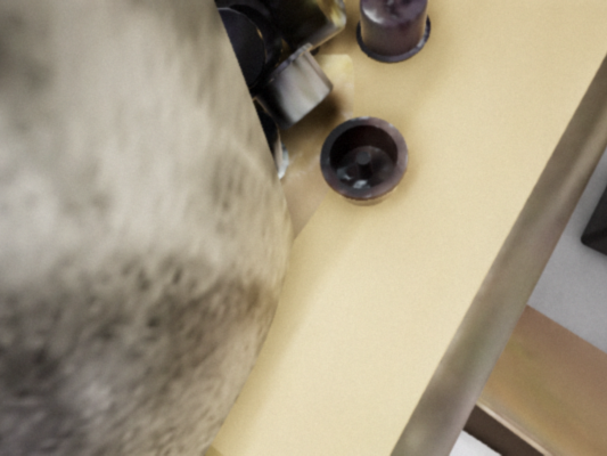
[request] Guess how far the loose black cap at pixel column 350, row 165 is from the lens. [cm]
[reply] 9.5 cm
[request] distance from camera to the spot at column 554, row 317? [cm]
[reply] 54.2 cm
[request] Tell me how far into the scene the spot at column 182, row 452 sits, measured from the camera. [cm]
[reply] 8.0 cm
